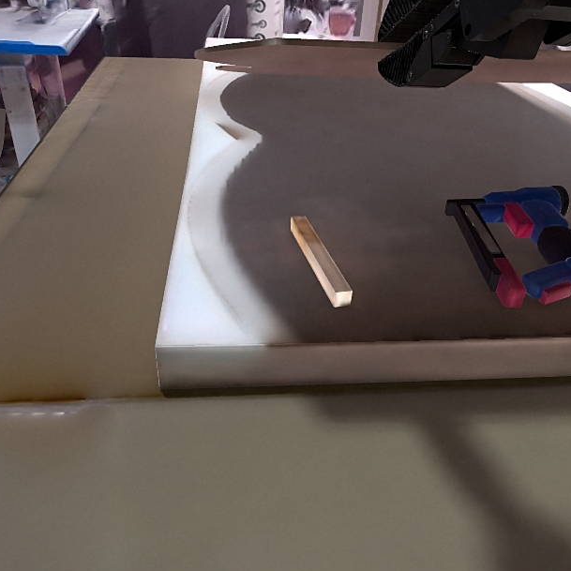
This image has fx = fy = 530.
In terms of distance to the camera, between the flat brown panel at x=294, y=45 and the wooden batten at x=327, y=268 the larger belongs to the wooden batten.
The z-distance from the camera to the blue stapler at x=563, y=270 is 53.7 cm.
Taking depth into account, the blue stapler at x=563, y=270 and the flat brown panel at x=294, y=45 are 36.9 cm apart.
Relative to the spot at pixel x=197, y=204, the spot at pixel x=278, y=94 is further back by 45.7 cm.
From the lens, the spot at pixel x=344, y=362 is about 47.9 cm away.
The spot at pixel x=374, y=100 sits 112.8 cm from the camera.
